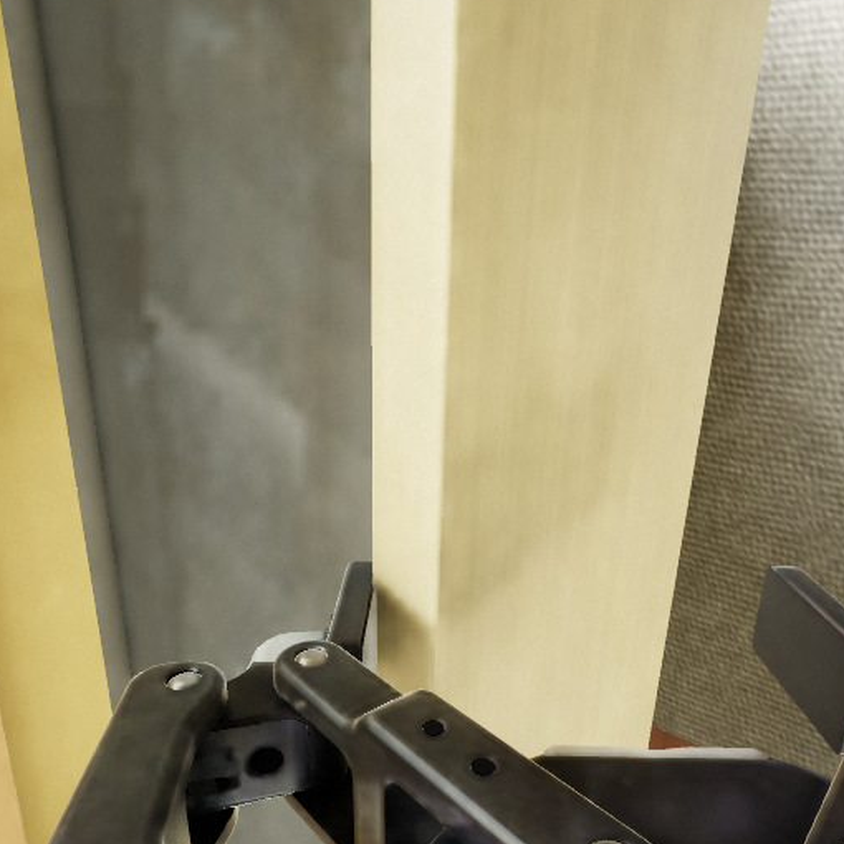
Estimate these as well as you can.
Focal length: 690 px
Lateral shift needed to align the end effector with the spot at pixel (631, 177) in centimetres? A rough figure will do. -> Approximately 2 centimetres to the right.
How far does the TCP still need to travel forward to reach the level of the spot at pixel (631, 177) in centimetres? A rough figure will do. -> Roughly 4 centimetres ahead of the tips.
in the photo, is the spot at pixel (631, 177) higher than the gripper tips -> Yes.
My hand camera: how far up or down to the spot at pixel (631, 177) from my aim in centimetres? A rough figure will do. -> Move 9 centimetres up.
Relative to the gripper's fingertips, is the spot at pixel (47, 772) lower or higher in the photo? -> The spot at pixel (47, 772) is lower in the photo.
